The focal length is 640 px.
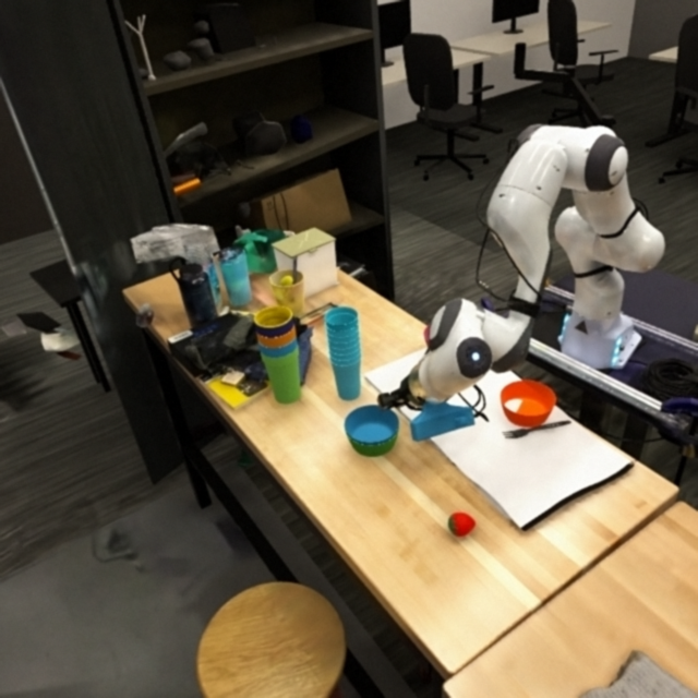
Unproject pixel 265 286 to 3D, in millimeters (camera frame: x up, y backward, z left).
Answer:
(196, -2016, 261)

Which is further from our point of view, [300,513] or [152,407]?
[152,407]

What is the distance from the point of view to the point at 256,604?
1514 mm

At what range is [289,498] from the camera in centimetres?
142.3

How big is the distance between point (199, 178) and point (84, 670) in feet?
5.818

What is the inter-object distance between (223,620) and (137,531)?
123.1 centimetres

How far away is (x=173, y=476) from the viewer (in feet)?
9.246

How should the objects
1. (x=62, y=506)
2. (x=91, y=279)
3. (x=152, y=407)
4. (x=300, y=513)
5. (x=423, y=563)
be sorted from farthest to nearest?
(x=62, y=506)
(x=152, y=407)
(x=91, y=279)
(x=300, y=513)
(x=423, y=563)

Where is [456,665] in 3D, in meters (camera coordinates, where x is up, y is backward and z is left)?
(-0.498, -1.011, -0.169)

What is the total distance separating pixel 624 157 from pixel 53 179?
5.347 feet

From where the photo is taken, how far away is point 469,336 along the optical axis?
1.095 m

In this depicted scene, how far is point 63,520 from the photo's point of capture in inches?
104.95

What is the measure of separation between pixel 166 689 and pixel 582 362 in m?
1.629

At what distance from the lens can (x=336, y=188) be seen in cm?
277.4

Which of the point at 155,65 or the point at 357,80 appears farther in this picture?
the point at 357,80

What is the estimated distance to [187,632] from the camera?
2.204m

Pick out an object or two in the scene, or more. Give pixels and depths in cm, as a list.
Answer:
- dark flask (190, 275): 174.0 cm
- orange bowl (530, 410): 145.1 cm
- blue bowl (376, 426): 144.2 cm
- yellow book (226, 394): 158.2 cm

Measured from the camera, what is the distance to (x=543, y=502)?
1233 mm
